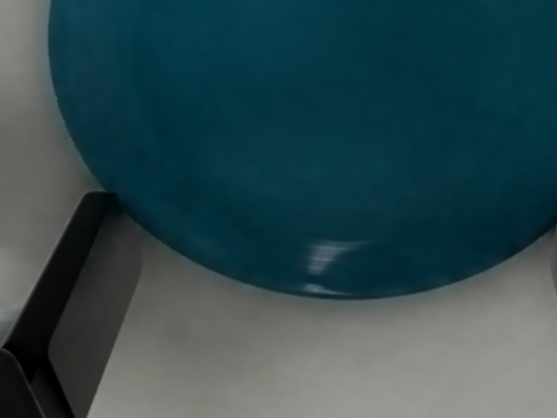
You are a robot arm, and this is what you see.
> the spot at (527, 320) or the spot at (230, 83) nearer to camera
I'd say the spot at (230, 83).
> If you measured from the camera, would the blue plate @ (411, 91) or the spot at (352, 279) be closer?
The blue plate @ (411, 91) is nearer the lens.
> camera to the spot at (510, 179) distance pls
Looks like 133 mm.
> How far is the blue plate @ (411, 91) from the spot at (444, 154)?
Somewhere around 16 mm.
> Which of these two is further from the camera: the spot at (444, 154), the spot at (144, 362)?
The spot at (144, 362), it's more distant.
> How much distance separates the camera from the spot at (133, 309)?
It's roughly 178 mm from the lens.
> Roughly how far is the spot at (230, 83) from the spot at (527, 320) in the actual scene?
approx 92 mm
